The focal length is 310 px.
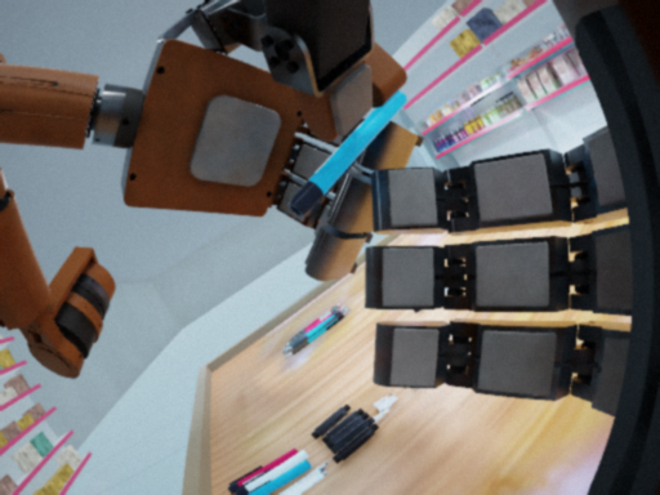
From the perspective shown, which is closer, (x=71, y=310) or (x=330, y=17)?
(x=330, y=17)

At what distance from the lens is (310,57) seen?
79mm

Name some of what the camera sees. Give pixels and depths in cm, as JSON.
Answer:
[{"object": "dark grey pen grip", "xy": [333, 418], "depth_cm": 27.4}, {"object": "teal cylinder", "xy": [304, 203], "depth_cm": 12.5}, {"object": "pink pen barrel", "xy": [284, 456], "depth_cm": 24.9}]

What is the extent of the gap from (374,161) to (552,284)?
0.106m

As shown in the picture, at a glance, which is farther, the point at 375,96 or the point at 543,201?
the point at 375,96

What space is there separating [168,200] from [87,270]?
0.780ft

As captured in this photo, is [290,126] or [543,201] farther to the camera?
[290,126]

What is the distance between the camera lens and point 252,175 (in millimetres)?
233

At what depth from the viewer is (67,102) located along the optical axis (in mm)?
117

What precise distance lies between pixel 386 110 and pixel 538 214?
0.085 m

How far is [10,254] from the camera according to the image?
152 millimetres

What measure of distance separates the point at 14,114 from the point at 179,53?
0.360 feet

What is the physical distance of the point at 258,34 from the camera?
132mm

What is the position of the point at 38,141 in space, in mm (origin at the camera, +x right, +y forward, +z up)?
(-175, 118, 64)

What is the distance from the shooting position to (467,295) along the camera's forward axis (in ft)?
0.431

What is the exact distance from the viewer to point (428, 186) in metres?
0.131

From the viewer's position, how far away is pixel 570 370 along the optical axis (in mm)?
94

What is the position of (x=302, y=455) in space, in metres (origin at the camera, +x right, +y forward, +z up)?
(-0.026, 0.242, -0.194)
